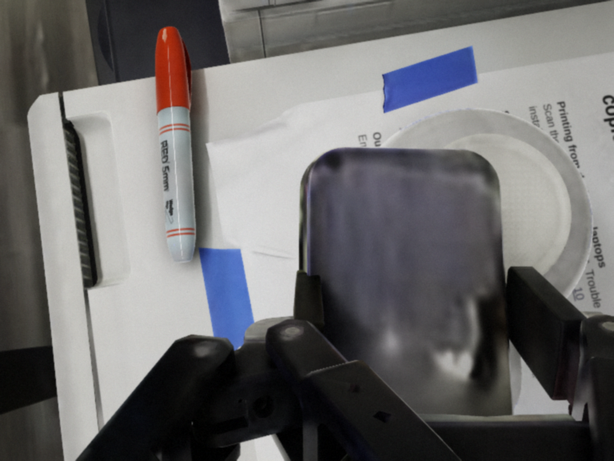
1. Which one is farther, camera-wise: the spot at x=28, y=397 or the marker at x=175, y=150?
the spot at x=28, y=397
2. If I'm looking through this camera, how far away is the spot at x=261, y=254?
12.7 in
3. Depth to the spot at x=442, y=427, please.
3.7 in
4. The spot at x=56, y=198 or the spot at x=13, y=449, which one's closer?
the spot at x=56, y=198
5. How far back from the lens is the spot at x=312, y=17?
13.4 in
